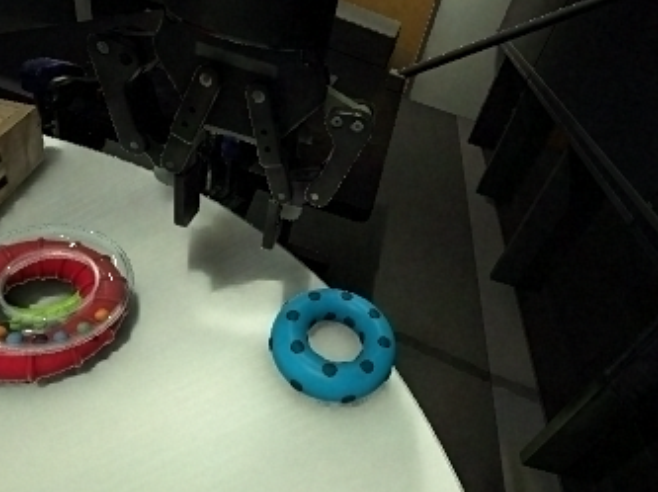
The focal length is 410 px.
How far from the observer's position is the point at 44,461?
0.798 ft

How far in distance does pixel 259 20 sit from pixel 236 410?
9.05 inches

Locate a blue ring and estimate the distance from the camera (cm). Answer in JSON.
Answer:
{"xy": [368, 374], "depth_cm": 28.9}

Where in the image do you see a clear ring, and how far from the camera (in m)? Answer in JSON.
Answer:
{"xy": [16, 328], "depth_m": 0.242}

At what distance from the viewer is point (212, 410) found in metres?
0.279

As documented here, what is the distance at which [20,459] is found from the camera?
242 mm

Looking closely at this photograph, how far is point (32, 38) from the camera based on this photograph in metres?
0.685

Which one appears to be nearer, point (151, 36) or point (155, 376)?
point (151, 36)

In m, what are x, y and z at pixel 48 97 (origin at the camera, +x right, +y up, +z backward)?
(-0.312, 0.170, -0.509)

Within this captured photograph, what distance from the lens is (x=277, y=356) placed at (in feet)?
0.967

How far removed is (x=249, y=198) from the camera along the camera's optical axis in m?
0.592

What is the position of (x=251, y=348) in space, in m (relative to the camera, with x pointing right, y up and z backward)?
(-0.054, -0.076, -0.318)

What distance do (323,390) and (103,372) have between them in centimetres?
13.8

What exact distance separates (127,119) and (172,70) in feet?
0.126

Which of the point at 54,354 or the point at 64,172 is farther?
the point at 64,172

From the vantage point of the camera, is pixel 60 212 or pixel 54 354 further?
pixel 60 212

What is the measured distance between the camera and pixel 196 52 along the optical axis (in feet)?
0.657

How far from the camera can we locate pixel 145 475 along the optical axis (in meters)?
0.246

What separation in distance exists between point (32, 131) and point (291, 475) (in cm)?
36.3
